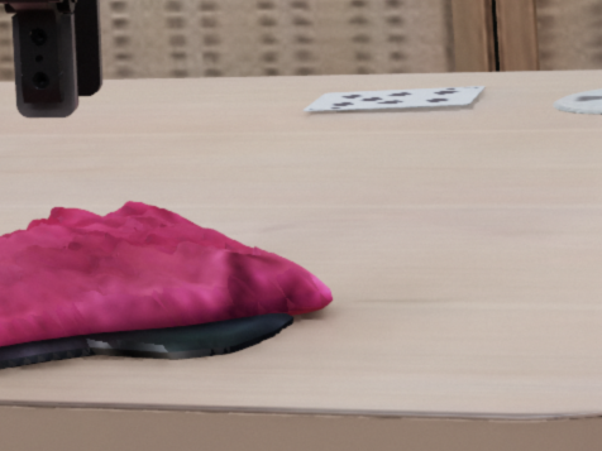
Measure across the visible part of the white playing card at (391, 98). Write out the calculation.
Actual span ≈ 8.7 cm
Opposite edges: (312, 102), (477, 95)
Apparent span = √((477 − 312)² + (102 − 95)²) = 165 px
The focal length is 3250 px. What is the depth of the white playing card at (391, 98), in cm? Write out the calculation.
Depth = focal length × actual span / apparent span = 3250 × 8.7 / 165 = 171.4 cm
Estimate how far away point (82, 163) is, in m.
1.591
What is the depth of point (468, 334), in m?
1.155
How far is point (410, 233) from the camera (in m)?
1.346
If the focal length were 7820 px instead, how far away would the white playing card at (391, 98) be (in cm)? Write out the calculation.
Depth = focal length × actual span / apparent span = 7820 × 8.7 / 165 = 412.3 cm
